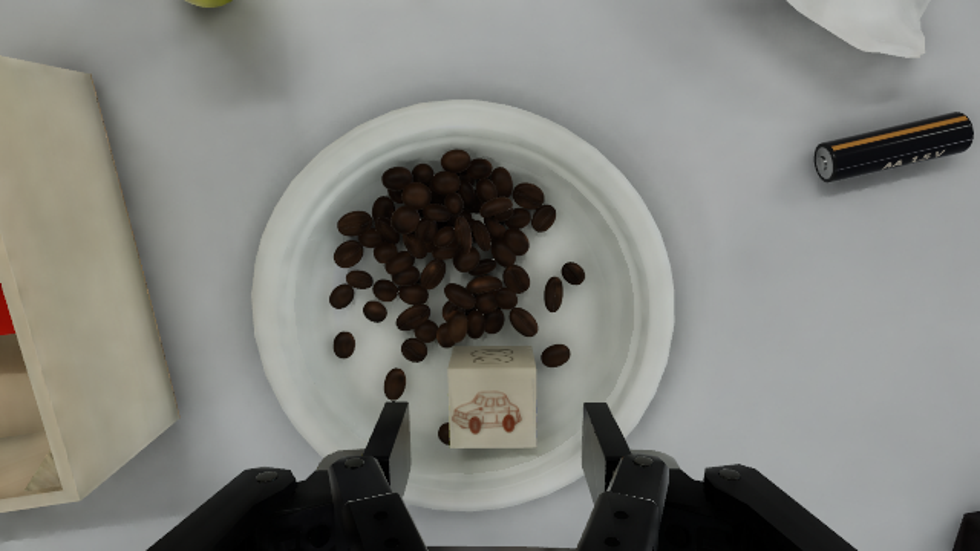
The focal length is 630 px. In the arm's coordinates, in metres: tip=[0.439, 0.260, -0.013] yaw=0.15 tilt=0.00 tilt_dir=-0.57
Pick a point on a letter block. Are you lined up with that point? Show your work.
Letter block: pixel (495, 397)
Going straight down, the gripper lands at: (495, 405)
Offset right in the picture ≈ 0.000 m
Offset up in the picture ≈ 0.003 m
Picture right, in the arm's axes = (cos(yaw), sin(yaw)) = (cos(0.15), sin(0.15)) = (0.989, 0.149)
Picture up, in the arm's axes = (-sin(yaw), cos(yaw)) = (-0.149, 0.989)
Move = offset right * picture right + offset up * picture up = 0.000 * (0.989, 0.149) + 0.003 * (-0.149, 0.989) = (0.000, 0.003) m
New position = tip + move = (0.439, 0.260) + (0.000, 0.003) = (0.439, 0.263) m
Length of the move = sqrt(0.000^2 + 0.003^2) = 0.003 m
Lined up (within 0.02 m)? 0.003 < 0.02, so yes
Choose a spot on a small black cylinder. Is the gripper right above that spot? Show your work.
Small black cylinder: pixel (839, 158)
Going straight down, the gripper lands at: (495, 405)
Offset right in the picture ≈ 0.118 m
Offset up in the picture ≈ 0.083 m
Picture right, in the arm's axes = (cos(yaw), sin(yaw)) = (cos(0.15), sin(0.15)) = (0.989, 0.149)
Picture up, in the arm's axes = (-sin(yaw), cos(yaw)) = (-0.149, 0.989)
Move = offset right * picture right + offset up * picture up = 0.118 * (0.989, 0.149) + 0.083 * (-0.149, 0.989) = (0.104, 0.100) m
New position = tip + move = (0.439, 0.260) + (0.104, 0.100) = (0.543, 0.360) m
Length of the move = sqrt(0.104^2 + 0.100^2) = 0.144 m
Lined up (within 0.02 m)? 0.144 >= 0.02, so no
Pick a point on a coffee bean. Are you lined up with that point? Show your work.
Coffee bean: pixel (352, 222)
Going straight down, the gripper lands at: (495, 405)
Offset right in the picture ≈ -0.051 m
Offset up in the picture ≈ 0.060 m
Picture right, in the arm's axes = (cos(yaw), sin(yaw)) = (cos(0.15), sin(0.15)) = (0.989, 0.149)
Picture up, in the arm's axes = (-sin(yaw), cos(yaw)) = (-0.149, 0.989)
Move = offset right * picture right + offset up * picture up = -0.051 * (0.989, 0.149) + 0.060 * (-0.149, 0.989) = (-0.059, 0.052) m
New position = tip + move = (0.439, 0.260) + (-0.059, 0.052) = (0.380, 0.312) m
Length of the move = sqrt((-0.059)^2 + 0.052^2) = 0.079 m
Lined up (within 0.02 m)? 0.079 >= 0.02, so no
